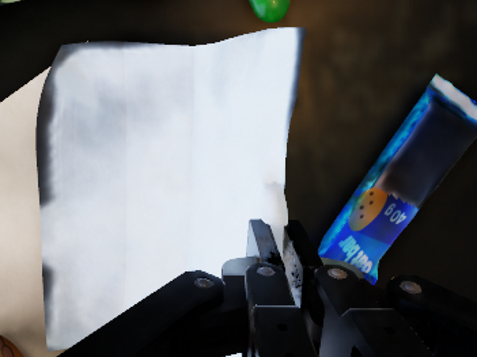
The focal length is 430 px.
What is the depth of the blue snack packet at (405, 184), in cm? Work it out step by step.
Physical span ≈ 4.0 cm
Opposite edges: (374, 163), (426, 198)
Span in pixels = √((426 - 374)² + (198 - 163)²) = 63 px
Distance from the camera = focal length × physical span / span in pixels = 430 × 4.0 / 63 = 27.3 cm
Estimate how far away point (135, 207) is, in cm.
24.7
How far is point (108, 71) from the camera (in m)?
0.229
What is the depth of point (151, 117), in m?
0.236
